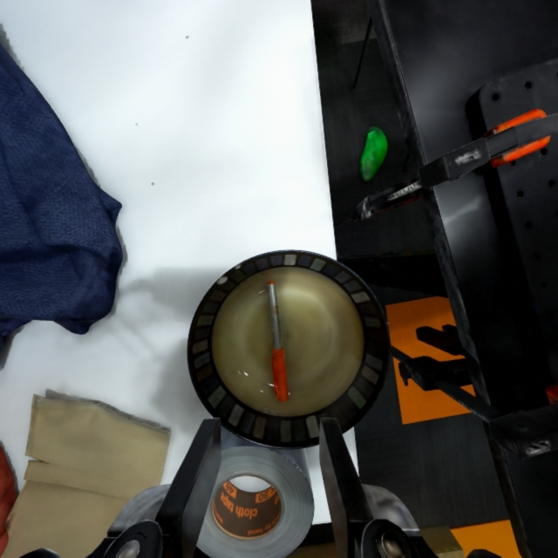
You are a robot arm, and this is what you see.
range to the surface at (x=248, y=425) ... 21.8 centimetres
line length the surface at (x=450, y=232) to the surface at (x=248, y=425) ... 26.6 centimetres
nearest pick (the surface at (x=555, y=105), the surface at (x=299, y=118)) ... the surface at (x=555, y=105)
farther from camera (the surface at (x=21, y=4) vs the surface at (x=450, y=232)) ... the surface at (x=21, y=4)
